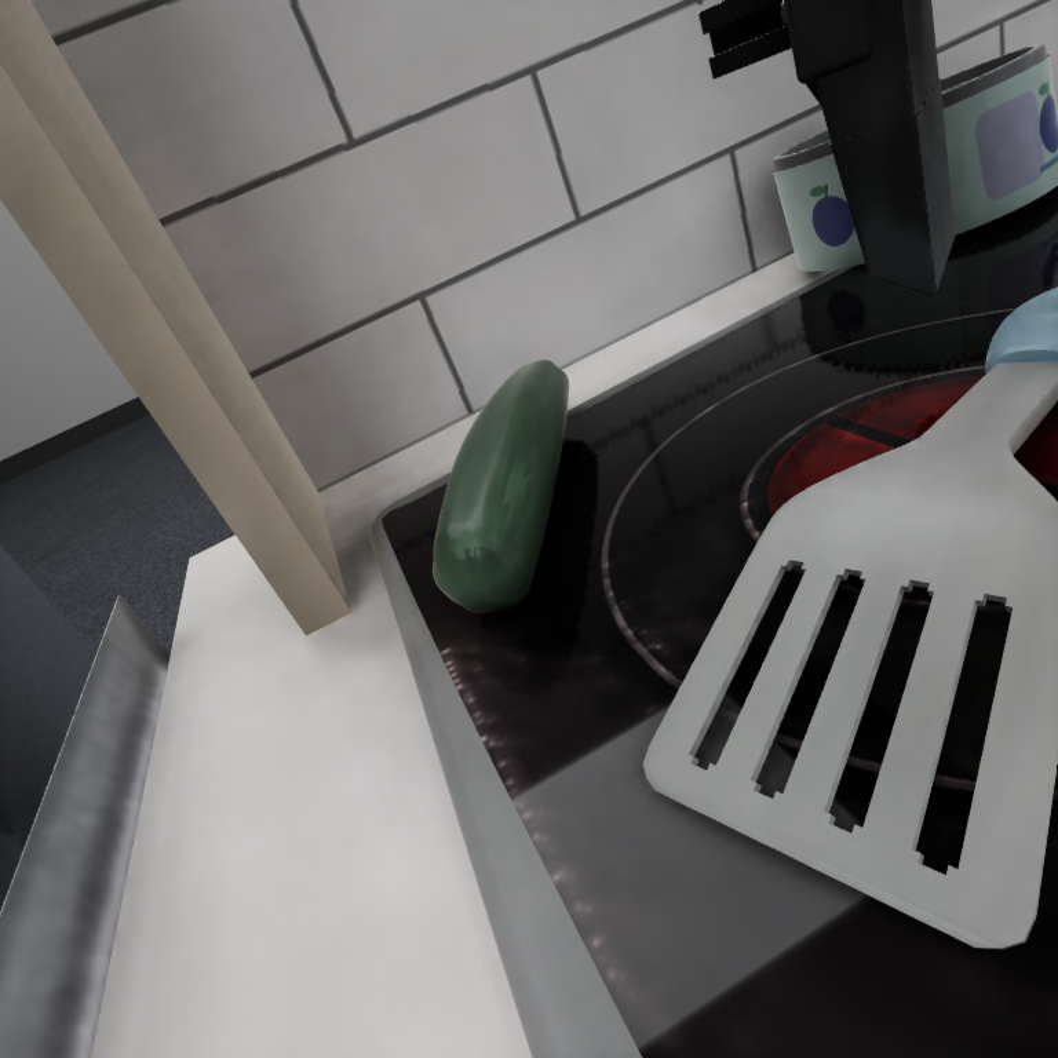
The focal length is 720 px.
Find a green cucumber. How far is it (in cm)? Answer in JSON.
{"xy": [491, 568], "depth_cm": 10.3}
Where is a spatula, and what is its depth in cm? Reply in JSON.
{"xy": [952, 546], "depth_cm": 7.0}
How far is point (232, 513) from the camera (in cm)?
12.6
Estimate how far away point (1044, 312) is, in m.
0.108
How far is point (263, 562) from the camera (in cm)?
13.2
